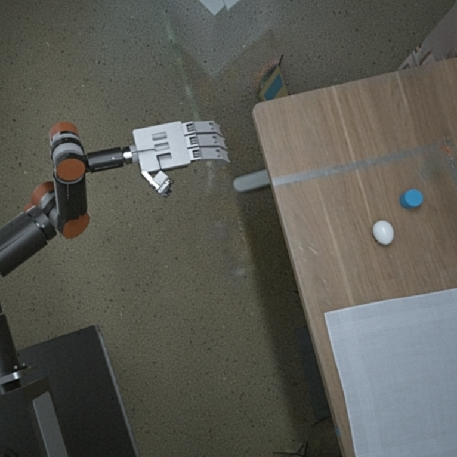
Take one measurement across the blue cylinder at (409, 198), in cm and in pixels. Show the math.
Physical size ≈ 5.6 cm
Edges: (400, 204), (421, 193)
Size in the image = sqrt((421 - 400)^2 + (204 - 193)^2) = 24 px
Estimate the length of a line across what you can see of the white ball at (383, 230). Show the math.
Physical size ≈ 5.7 cm
Edges: (383, 220), (383, 244)
Size in the image = 244 - 220 = 24 px
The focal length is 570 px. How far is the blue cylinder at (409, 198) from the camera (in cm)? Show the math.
Distance = focal length * physical size / size in the image = 570 * 5.6 / 24 = 133.0 cm
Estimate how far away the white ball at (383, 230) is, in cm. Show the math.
Distance = focal length * physical size / size in the image = 570 * 5.7 / 24 = 135.4 cm
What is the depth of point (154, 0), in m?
2.55
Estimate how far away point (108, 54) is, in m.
2.52
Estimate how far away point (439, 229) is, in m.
1.44
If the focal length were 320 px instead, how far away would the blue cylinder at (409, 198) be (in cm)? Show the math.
Distance = focal length * physical size / size in the image = 320 * 5.6 / 24 = 74.7 cm
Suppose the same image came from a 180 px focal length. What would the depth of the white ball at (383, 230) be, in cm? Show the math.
Distance = focal length * physical size / size in the image = 180 * 5.7 / 24 = 42.8 cm
